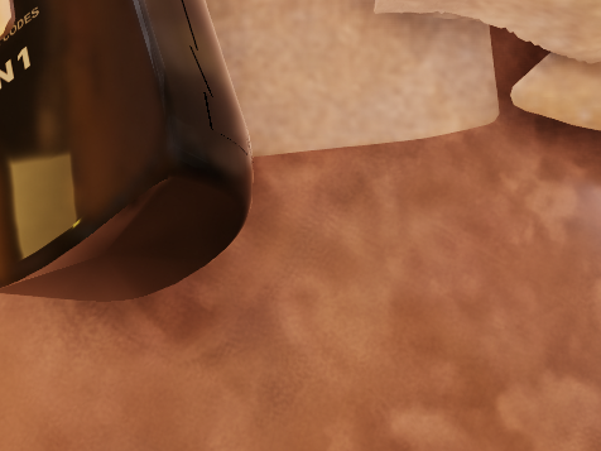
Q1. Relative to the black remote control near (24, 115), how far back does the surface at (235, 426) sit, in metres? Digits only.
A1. 0.047

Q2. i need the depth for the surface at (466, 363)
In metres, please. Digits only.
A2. 0.138

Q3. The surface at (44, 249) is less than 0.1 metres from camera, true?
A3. yes

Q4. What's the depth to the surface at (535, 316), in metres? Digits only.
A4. 0.142

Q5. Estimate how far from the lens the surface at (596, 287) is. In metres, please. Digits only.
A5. 0.146

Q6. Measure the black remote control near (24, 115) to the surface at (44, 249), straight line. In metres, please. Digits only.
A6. 0.017

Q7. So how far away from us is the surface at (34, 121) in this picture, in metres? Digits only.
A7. 0.080

